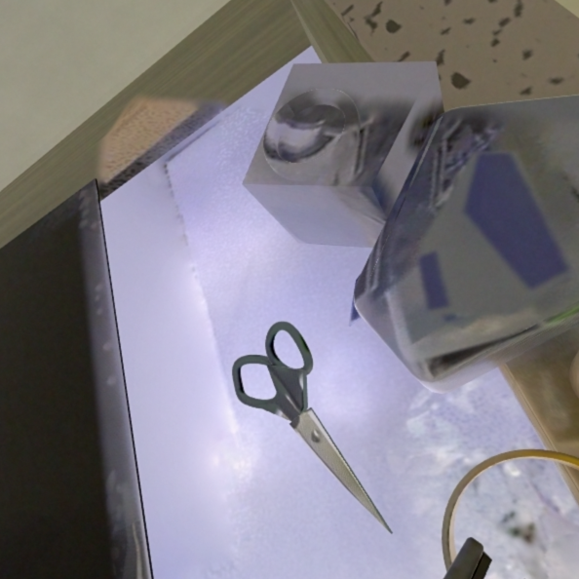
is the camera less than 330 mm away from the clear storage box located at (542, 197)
Yes.

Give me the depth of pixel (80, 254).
410 mm or so.

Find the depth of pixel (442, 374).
Maybe 188 mm.

